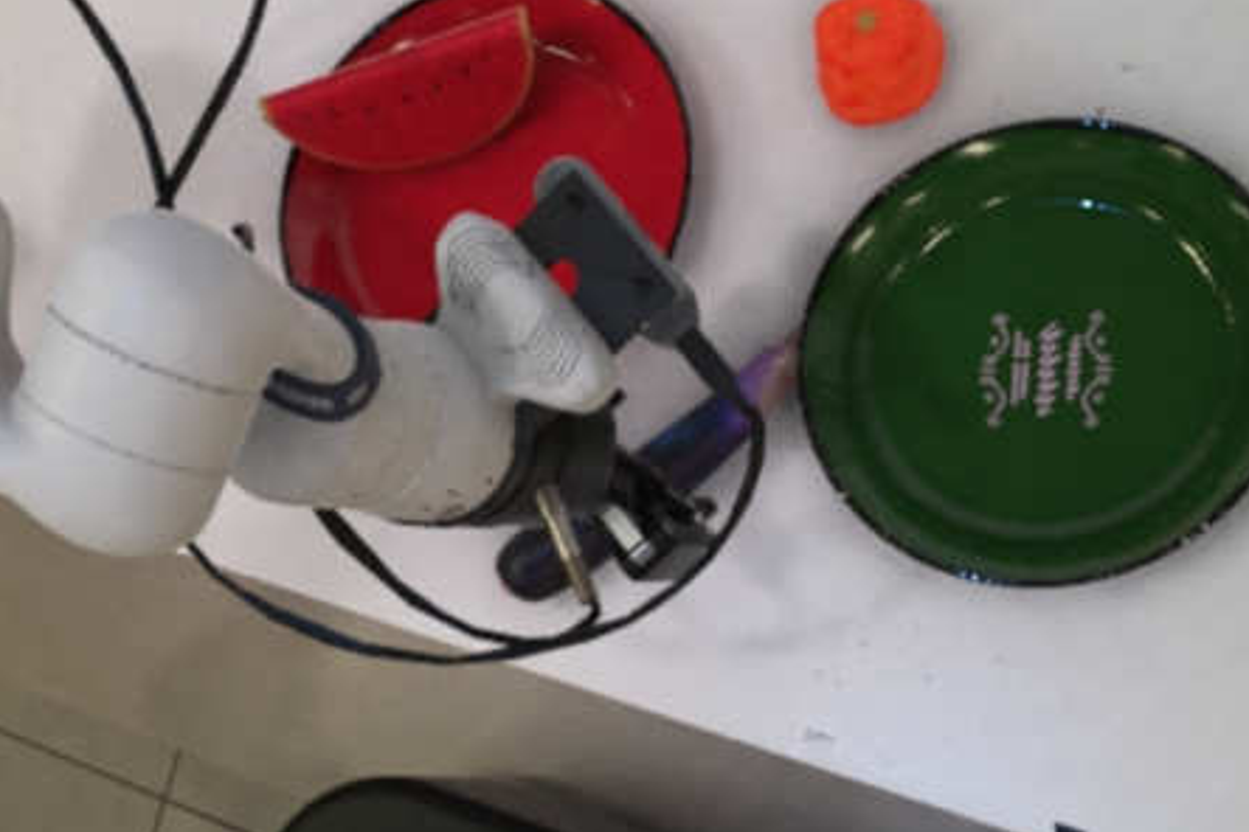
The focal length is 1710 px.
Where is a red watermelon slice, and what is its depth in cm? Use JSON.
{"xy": [355, 111], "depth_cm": 92.9}
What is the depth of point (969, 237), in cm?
84.6
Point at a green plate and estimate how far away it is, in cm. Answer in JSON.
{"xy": [1073, 406], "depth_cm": 81.6}
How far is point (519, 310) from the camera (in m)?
0.627
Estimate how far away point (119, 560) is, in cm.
171.3
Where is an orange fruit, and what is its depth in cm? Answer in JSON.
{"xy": [879, 40], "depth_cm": 82.9}
